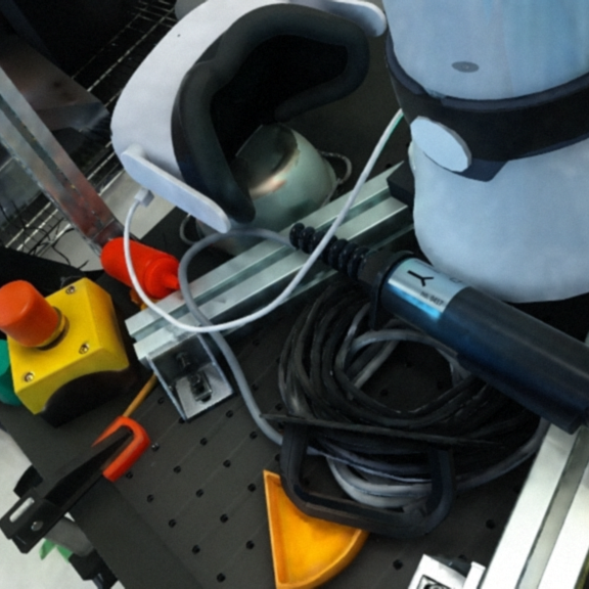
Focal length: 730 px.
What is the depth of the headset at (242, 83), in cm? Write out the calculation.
True span ≈ 11.0 cm
Endpoints: (173, 27), (289, 120)
Span in pixels = √((289 − 173)² + (120 − 27)²) = 149 px
Distance = focal length × true span / span in pixels = 730 × 11.0 / 149 = 53.9 cm
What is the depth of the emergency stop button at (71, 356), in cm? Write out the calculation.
True span ≈ 9.3 cm
Endpoints: (49, 295), (90, 410)
Span in pixels = √((90 − 49)² + (410 − 295)²) = 122 px
Distance = focal length × true span / span in pixels = 730 × 9.3 / 122 = 55.6 cm
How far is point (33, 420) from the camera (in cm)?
56.9
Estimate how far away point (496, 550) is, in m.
0.362
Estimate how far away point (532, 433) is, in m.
0.413
